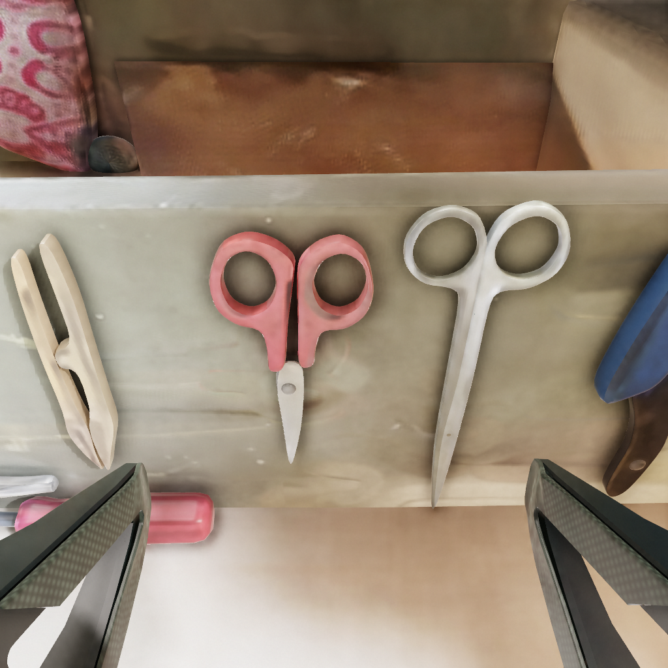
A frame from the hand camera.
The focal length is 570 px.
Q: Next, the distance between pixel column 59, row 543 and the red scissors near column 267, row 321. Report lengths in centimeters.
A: Approximately 13.5cm.
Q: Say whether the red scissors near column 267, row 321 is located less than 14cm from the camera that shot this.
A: No.
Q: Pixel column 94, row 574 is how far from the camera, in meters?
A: Approximately 0.123m.
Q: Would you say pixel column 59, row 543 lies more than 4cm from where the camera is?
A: Yes.
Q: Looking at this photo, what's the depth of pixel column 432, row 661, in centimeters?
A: Approximately 25.6cm.
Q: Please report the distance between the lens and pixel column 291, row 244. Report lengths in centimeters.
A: Approximately 21.1cm.
